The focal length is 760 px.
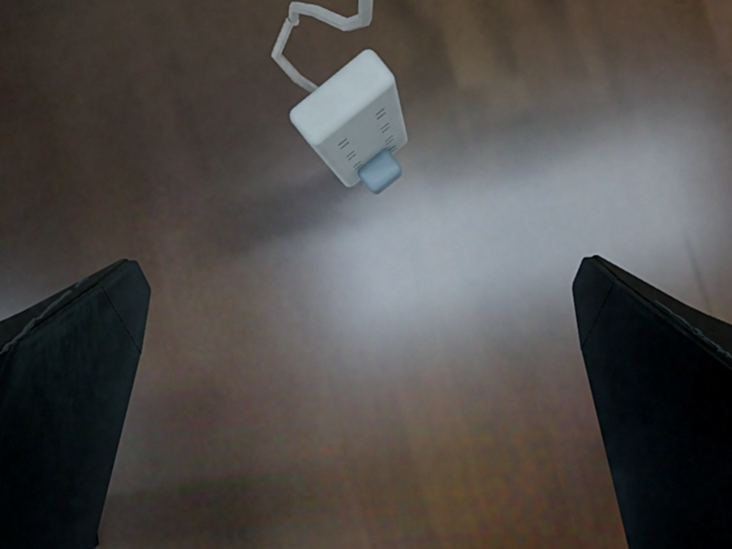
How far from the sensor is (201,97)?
80.0cm

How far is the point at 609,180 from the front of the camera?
0.793m

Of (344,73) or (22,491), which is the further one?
(344,73)

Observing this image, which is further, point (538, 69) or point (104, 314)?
point (538, 69)

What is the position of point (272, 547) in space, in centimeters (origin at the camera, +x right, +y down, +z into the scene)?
(-9.4, 27.3, 76.0)

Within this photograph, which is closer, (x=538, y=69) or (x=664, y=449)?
(x=664, y=449)

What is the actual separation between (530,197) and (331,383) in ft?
0.931

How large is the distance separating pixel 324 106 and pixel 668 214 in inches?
17.95

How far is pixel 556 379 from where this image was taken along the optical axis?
30.52 inches

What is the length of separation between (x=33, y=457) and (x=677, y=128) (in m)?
0.807

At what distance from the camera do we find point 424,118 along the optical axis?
79.9 centimetres

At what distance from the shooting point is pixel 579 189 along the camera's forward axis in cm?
79.2

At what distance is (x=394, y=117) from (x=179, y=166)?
12.23 inches

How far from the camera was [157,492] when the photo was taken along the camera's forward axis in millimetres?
765

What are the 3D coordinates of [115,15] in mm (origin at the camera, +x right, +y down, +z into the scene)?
(-267, -276, 808)

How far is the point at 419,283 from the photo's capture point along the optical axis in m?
0.784

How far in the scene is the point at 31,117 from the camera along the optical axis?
79.8cm
